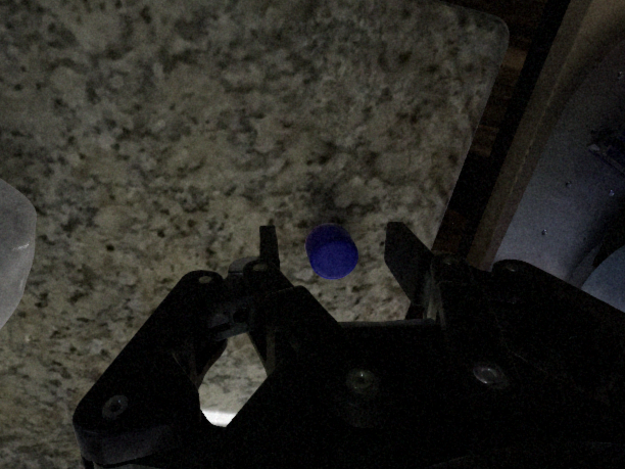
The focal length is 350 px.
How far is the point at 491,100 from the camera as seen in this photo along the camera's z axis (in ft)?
3.83

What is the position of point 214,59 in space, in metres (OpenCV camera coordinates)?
(-0.054, -0.096, 0.177)

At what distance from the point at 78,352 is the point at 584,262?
0.40 metres

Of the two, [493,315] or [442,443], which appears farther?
[493,315]

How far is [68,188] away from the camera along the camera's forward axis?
19.1 cm

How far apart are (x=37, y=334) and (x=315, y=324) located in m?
0.24

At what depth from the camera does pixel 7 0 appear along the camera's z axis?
0.15 metres

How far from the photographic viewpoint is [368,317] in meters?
0.27

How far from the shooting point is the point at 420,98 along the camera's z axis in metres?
0.21

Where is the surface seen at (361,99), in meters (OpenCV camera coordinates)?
(0.026, -0.080, 0.200)

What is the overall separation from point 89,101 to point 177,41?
0.06 metres

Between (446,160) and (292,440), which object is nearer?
(292,440)

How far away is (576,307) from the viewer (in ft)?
0.35

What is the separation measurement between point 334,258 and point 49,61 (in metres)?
0.19

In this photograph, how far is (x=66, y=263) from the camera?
0.21 metres

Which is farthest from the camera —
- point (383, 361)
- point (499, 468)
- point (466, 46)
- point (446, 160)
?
point (446, 160)

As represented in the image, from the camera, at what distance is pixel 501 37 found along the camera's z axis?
0.20 m

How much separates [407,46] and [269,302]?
16.9 centimetres

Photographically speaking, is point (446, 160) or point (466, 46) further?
point (446, 160)

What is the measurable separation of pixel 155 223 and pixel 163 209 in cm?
1.0

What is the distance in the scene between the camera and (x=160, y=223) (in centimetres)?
21.0

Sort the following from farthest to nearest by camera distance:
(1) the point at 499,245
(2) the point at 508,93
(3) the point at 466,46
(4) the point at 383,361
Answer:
(2) the point at 508,93
(1) the point at 499,245
(3) the point at 466,46
(4) the point at 383,361

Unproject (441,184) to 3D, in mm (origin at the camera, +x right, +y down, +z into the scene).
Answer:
(80, -34, 232)
